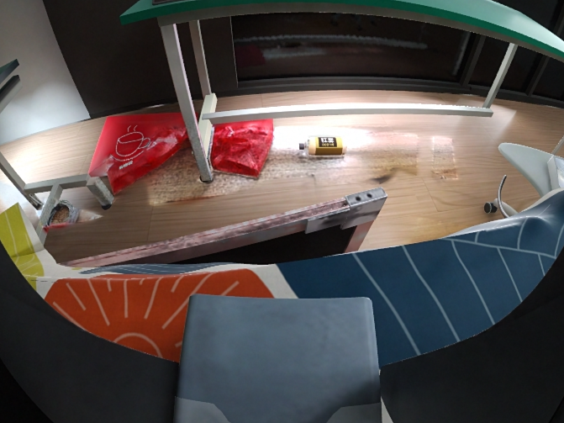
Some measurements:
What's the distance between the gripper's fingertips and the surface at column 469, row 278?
14.7 cm
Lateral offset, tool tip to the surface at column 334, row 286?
Right by 3.0 cm
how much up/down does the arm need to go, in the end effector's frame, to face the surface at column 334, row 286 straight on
Up by 0.9 cm
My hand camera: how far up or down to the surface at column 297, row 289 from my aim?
Up by 0.8 cm
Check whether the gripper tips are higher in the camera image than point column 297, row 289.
No
